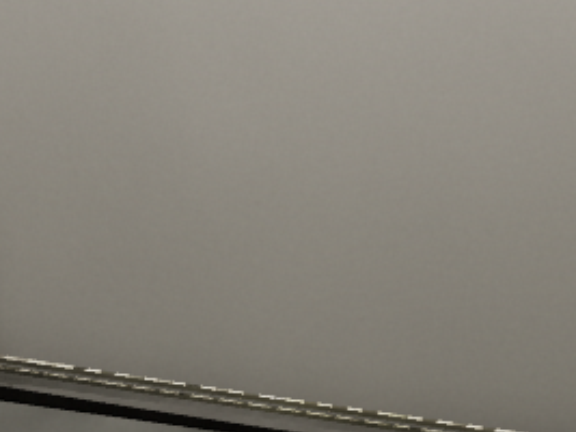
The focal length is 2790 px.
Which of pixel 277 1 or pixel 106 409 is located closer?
pixel 277 1

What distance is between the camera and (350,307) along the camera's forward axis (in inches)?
158.36

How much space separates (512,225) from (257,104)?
0.389 m

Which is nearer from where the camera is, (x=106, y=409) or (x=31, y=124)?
(x=31, y=124)

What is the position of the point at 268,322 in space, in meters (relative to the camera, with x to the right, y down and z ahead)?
(-0.028, 0.156, 4.096)

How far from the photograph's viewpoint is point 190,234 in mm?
4048

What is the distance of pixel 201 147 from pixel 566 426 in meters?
0.660

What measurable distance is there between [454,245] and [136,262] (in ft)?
1.679

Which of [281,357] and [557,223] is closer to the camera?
[557,223]

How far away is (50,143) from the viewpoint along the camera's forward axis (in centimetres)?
404.5

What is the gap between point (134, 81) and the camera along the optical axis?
3.917 metres

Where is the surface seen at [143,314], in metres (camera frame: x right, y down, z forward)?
(-0.215, 0.146, 4.176)

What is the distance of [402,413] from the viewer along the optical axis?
13.492ft

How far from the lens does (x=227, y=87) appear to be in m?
3.862

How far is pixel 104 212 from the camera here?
408.5 cm

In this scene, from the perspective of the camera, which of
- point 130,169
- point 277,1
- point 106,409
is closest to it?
point 277,1

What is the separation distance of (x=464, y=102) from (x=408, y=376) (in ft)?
1.691

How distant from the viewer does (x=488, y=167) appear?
3.778 metres

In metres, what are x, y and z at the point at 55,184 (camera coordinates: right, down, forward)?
(-0.340, -0.046, 4.089)

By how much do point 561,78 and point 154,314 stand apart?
832mm

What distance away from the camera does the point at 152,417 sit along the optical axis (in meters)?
4.272

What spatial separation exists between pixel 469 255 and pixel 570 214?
0.590 feet

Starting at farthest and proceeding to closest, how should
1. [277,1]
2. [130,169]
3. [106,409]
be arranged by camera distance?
[106,409] → [130,169] → [277,1]
